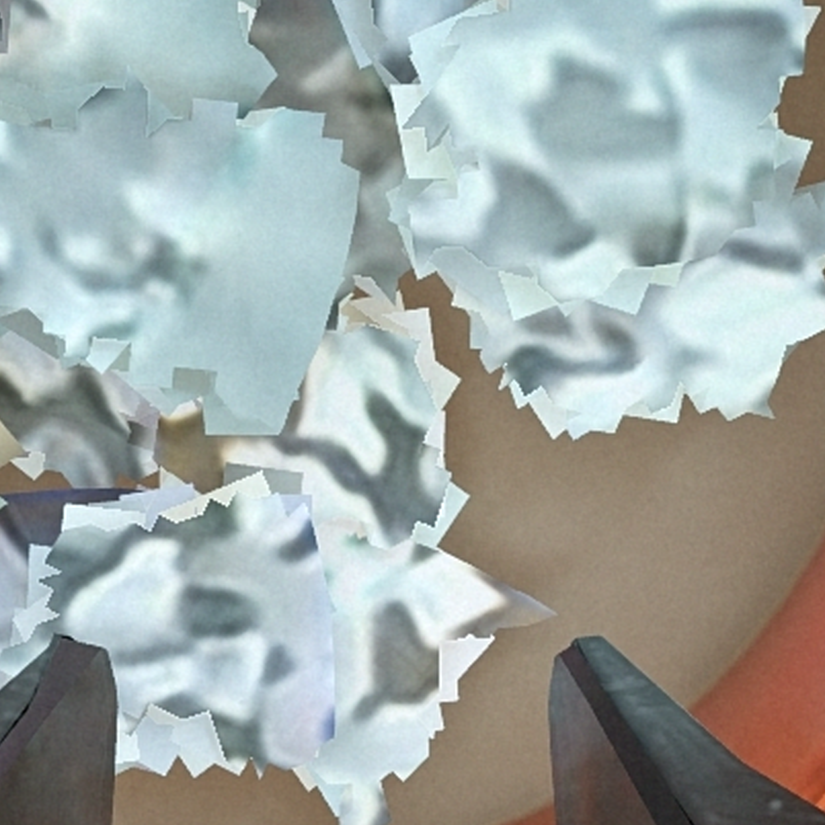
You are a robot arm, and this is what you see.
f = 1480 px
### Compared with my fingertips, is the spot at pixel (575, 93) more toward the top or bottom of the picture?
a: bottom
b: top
b: top

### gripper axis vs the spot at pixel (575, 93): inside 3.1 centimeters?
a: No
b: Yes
a: No

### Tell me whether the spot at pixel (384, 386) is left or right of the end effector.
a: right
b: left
a: right

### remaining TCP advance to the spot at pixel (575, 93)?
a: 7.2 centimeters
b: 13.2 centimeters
b: 13.2 centimeters

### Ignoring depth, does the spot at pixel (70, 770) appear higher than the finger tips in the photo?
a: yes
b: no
b: no

